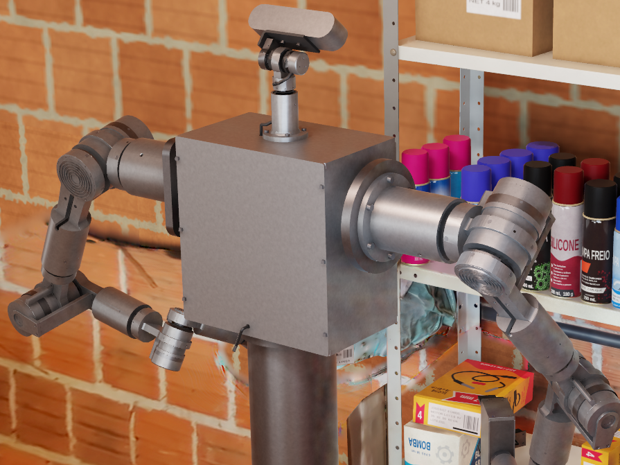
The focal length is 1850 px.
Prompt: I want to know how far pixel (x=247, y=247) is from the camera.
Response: 2.73 metres

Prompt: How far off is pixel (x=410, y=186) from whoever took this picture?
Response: 2.69 metres

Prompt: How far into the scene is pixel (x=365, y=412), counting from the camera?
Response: 3.31 metres

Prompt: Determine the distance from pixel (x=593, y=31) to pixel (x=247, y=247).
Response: 0.68 metres

